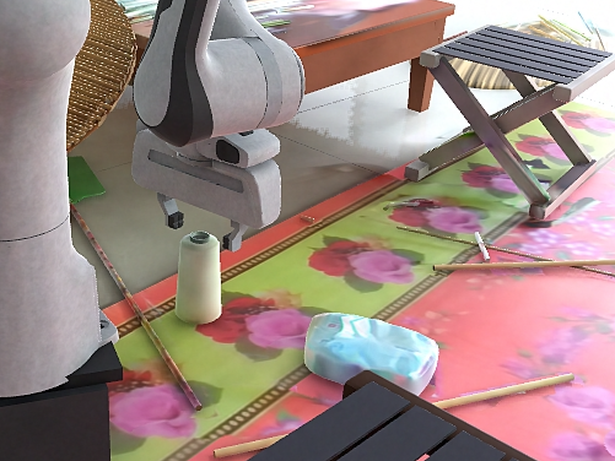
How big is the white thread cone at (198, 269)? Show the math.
Real size: about 11.5 cm
Edges: (198, 232), (198, 323)
Size in the image = 323 - 232 = 91 px
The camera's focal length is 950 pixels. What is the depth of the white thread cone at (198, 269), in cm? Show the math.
Depth = focal length * real size / size in the image = 950 * 11.5 / 91 = 120.1 cm
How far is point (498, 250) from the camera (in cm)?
146.8
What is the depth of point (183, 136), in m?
0.93
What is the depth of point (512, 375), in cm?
116.6
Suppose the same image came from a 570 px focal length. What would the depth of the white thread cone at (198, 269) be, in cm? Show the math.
Depth = focal length * real size / size in the image = 570 * 11.5 / 91 = 72.0 cm
